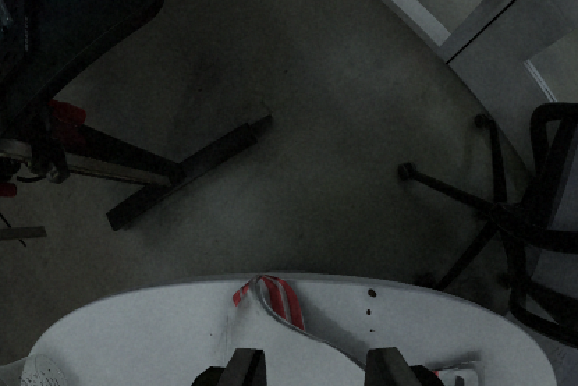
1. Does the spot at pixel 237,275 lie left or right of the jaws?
Left
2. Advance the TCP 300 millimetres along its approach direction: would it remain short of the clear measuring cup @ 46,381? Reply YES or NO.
NO
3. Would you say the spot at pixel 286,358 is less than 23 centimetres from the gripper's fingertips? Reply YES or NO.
YES
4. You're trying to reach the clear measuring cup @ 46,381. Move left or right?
Left
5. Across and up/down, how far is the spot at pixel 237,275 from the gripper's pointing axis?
Left 0.062 metres, then down 0.020 metres
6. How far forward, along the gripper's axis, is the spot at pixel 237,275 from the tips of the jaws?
0.186 metres
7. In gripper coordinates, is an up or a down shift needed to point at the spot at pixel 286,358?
Down
